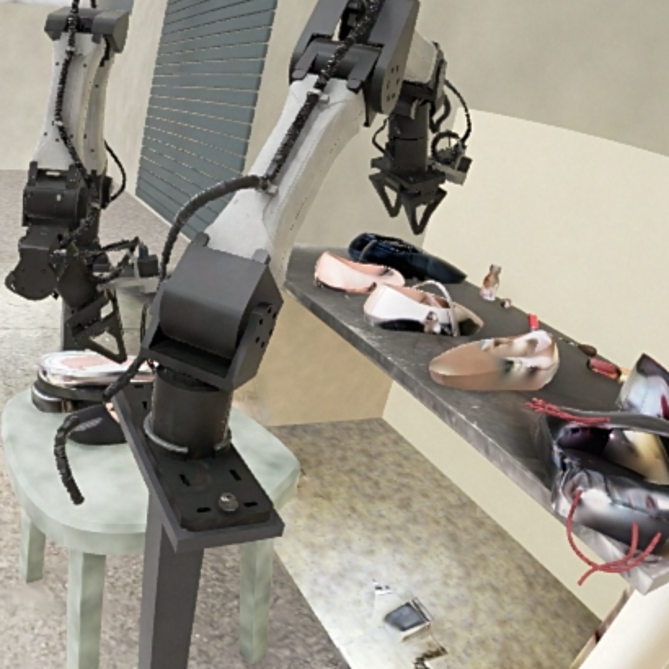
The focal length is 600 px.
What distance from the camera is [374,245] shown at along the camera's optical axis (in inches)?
49.72

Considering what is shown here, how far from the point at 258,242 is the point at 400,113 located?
41.0 cm

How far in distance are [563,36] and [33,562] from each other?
5.558 ft

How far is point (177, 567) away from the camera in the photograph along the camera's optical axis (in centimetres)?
48.1

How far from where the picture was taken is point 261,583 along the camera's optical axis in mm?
777

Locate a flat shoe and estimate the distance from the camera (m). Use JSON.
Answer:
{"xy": [403, 301], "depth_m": 0.913}

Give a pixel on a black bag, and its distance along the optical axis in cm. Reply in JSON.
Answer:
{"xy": [601, 483], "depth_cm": 50.1}

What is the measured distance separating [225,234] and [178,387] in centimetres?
12.0

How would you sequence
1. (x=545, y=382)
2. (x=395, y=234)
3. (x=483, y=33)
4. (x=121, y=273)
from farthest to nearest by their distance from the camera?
(x=395, y=234) > (x=483, y=33) > (x=545, y=382) > (x=121, y=273)

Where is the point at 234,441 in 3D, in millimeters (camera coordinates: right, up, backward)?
(-137, -145, -796)

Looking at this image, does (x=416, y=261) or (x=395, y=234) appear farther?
(x=395, y=234)

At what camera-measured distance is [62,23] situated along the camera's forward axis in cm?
62.2

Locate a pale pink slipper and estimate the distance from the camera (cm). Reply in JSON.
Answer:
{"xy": [335, 276], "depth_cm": 105.3}

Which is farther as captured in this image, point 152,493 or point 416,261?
point 416,261

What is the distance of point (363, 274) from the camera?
1079mm

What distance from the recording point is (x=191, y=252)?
0.430m

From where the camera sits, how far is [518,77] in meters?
1.521

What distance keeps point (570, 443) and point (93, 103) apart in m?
0.759

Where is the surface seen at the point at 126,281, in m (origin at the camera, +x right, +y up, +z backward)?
(-0.278, 0.075, -0.767)

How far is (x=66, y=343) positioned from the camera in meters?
0.972
